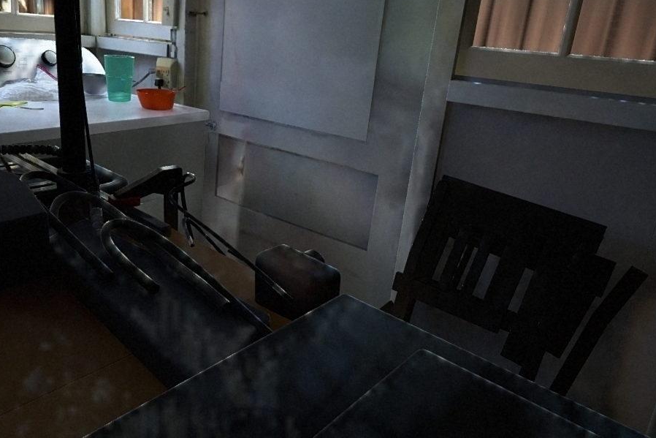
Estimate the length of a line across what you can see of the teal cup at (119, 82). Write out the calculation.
True size ≈ 14.3 cm
Endpoints: (119, 55), (119, 102)
Size in the image = 102 - 55 = 47 px
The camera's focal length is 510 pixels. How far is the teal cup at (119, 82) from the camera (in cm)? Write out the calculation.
Depth = focal length · true size / size in the image = 510 · 14.3 / 47 = 155.2 cm
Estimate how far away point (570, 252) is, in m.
1.103
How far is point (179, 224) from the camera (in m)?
1.557
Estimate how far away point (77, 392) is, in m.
0.367
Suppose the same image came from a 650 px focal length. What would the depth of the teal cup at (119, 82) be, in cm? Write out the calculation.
Depth = focal length · true size / size in the image = 650 · 14.3 / 47 = 197.8 cm
